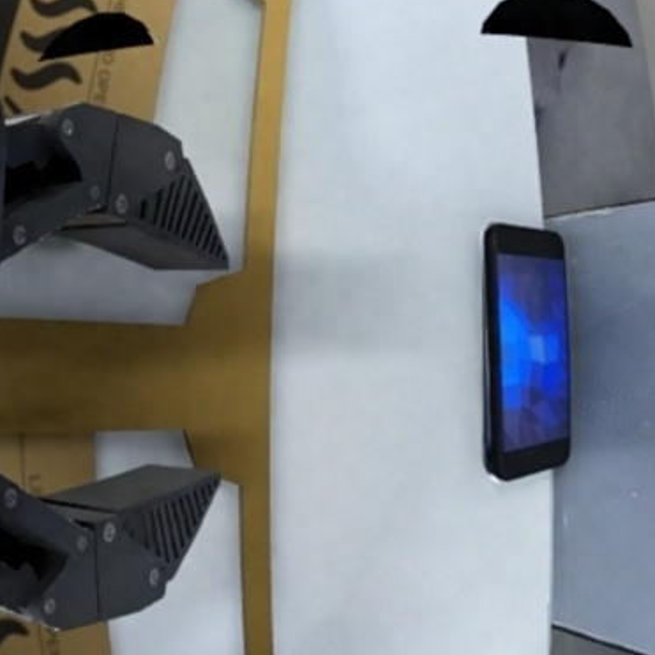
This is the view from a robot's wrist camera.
[INFO] the black phone at x=511, y=267 distance from viewpoint (centimetres): 40.3
[INFO] the spot at pixel x=97, y=429 observed depth (centimetres): 25.9
[INFO] further back: the spot at pixel x=119, y=592 or the spot at pixel x=135, y=419: spot at pixel x=135, y=419
[INFO] depth offset the spot at pixel x=0, y=399 relative to the spot at pixel x=59, y=525 (centimetres): 12.2
[INFO] sensor-to-spot at pixel x=216, y=417 distance (centimetres): 29.0
[INFO] the spot at pixel x=64, y=73 depth estimate (centimetres): 25.8
